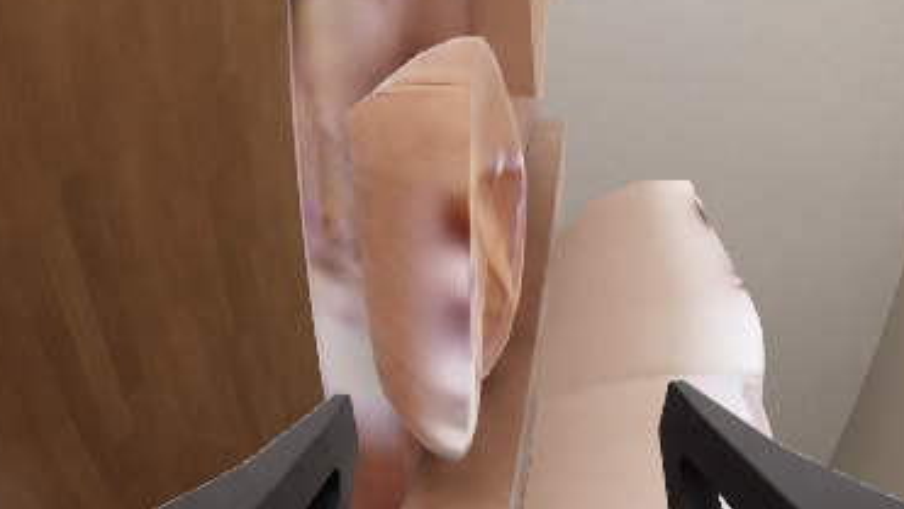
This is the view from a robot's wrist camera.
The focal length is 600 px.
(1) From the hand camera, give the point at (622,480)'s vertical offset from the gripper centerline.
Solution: 13.1 cm down
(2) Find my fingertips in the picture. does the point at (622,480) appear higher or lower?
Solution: Lower
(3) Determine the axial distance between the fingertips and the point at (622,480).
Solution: 9.0 cm
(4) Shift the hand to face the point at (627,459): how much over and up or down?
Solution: 6.1 cm to the right; 12.8 cm down
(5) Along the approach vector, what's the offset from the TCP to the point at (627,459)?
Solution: 10.2 cm
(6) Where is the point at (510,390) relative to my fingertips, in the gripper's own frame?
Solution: 0.6 cm to the right; 9.9 cm down; 11.9 cm forward
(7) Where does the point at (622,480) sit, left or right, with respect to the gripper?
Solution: Right
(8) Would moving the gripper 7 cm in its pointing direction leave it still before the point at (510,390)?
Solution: Yep
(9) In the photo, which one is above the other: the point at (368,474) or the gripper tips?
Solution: The gripper tips
